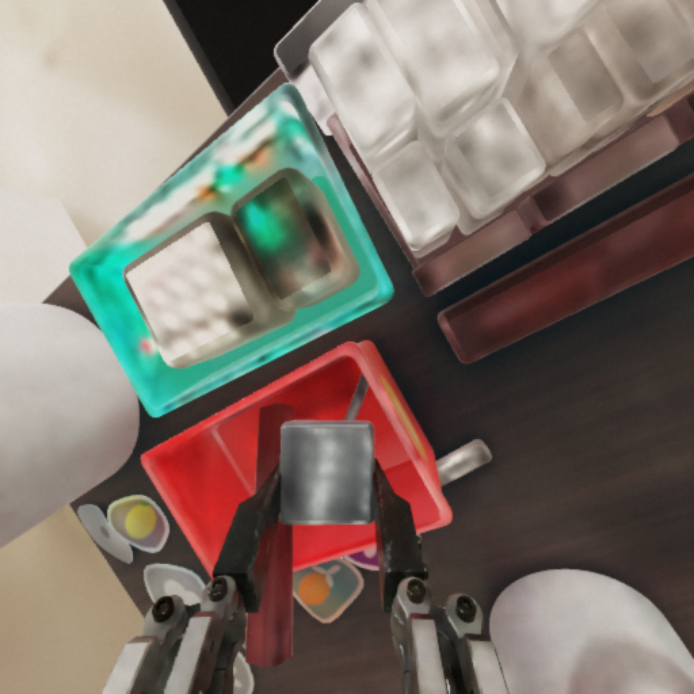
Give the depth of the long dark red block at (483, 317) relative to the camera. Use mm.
148 millimeters
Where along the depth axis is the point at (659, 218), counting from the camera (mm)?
125 millimeters
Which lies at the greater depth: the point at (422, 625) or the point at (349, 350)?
the point at (349, 350)
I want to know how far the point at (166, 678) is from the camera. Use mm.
86 millimeters
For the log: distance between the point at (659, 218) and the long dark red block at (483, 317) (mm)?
74 millimeters
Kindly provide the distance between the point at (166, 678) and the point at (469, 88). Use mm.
187 millimeters
